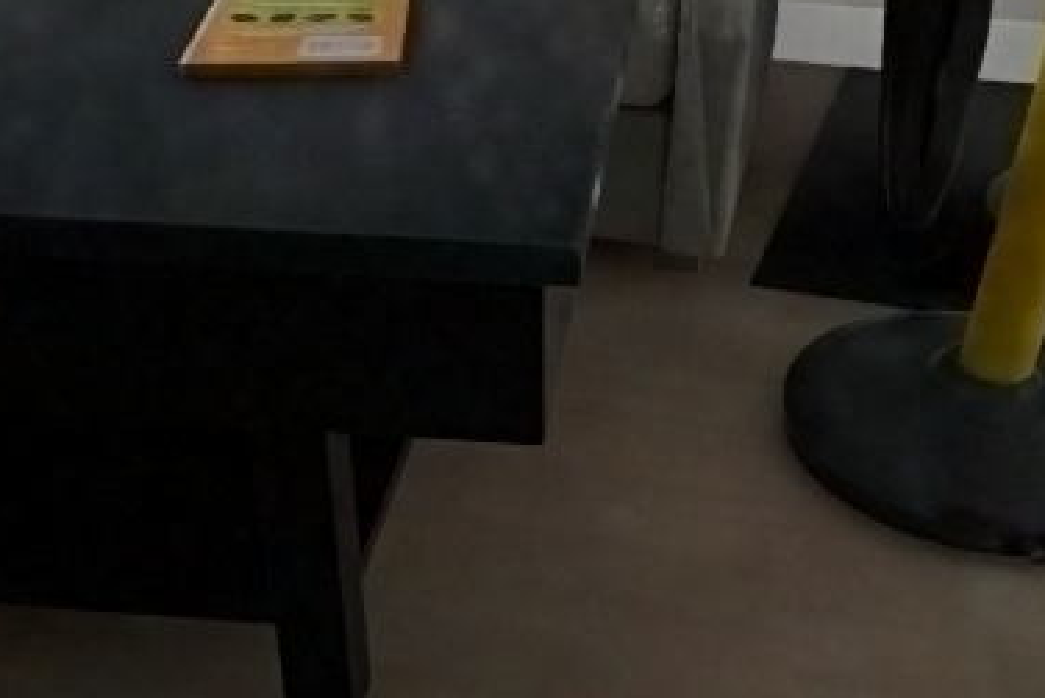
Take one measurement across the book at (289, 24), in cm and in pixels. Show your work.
Real size ≈ 13.2 cm
Endpoints: (200, 26), (405, 23)
Apparent size = √((405 - 200)² + (26 - 23)²) = 205 px
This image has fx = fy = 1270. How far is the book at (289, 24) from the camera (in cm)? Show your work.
Depth = focal length · real size / apparent size = 1270 · 13.2 / 205 = 81.8 cm
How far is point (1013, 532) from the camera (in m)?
0.993
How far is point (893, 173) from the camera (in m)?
1.420
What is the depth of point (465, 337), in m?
0.635
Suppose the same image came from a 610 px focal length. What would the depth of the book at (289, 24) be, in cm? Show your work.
Depth = focal length · real size / apparent size = 610 · 13.2 / 205 = 39.3 cm
